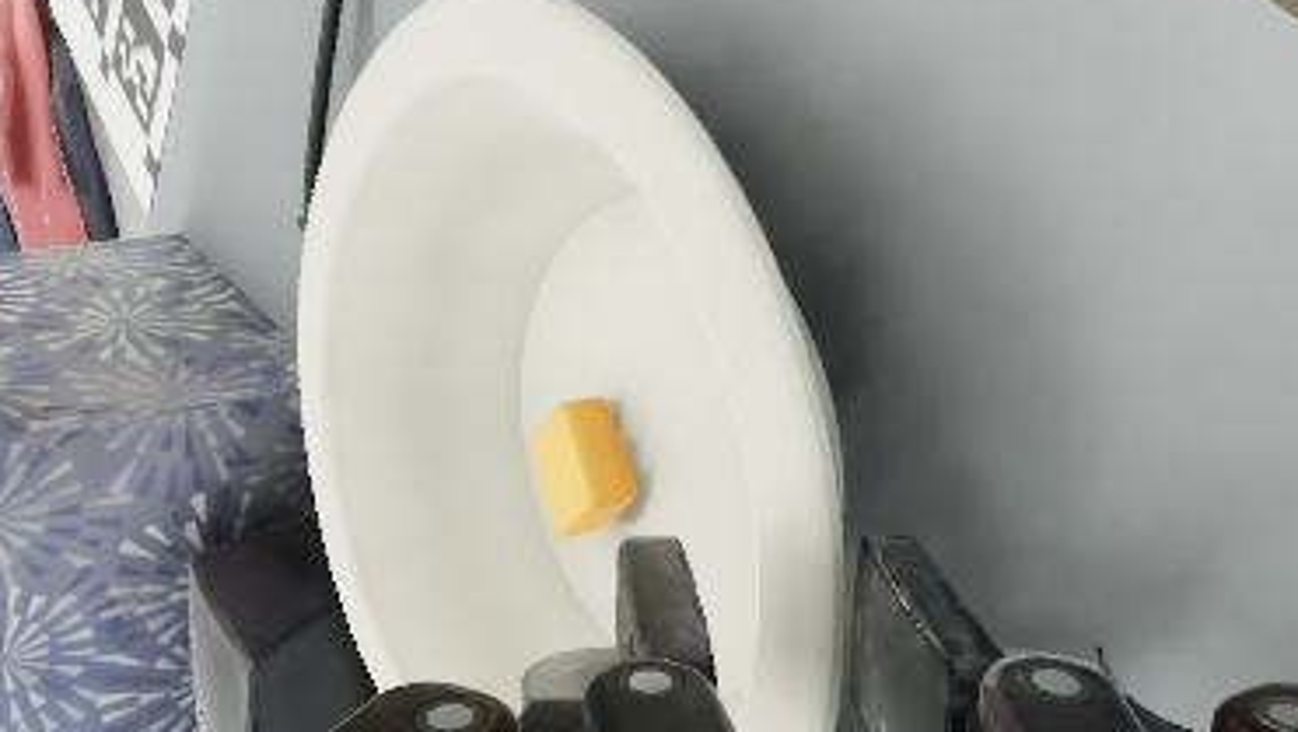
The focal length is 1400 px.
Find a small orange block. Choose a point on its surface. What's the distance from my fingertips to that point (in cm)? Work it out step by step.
Where the fingertips would meet: at (758, 613), depth ≈ 17.3 cm
Small orange block: at (586, 453), depth ≈ 25.5 cm
Forward = object depth − fingertip depth = 25.5 − 17.3 = 8.2 cm
Right of the fingertips ≈ -1.6 cm
Down from the fingertips ≈ -2.0 cm
Distance = √(forward² + right² + down²) = √(8.2² + (-1.6)² + (-2.0)²) = 8.6 cm
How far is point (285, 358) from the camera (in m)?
0.375
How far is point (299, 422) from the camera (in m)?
0.367
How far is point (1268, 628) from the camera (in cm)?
16.4
